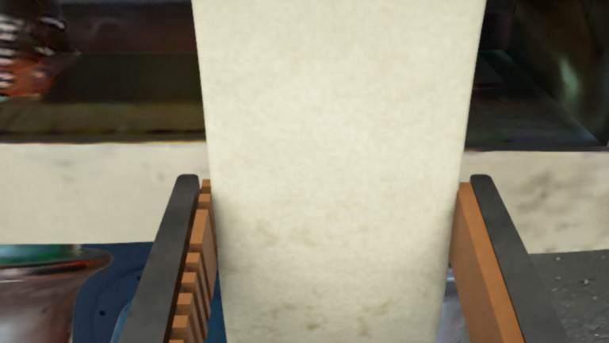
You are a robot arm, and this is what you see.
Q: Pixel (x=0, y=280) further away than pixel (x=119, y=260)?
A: no
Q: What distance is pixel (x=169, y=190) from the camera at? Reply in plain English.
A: Pixel (x=169, y=190) lies at roughly 8.7 in from the camera.
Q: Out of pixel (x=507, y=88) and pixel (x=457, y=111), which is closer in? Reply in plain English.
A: Of pixel (x=457, y=111) and pixel (x=507, y=88), the one nearer the lens is pixel (x=457, y=111).
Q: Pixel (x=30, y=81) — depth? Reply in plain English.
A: The image puts pixel (x=30, y=81) at a depth of 11.6 in.
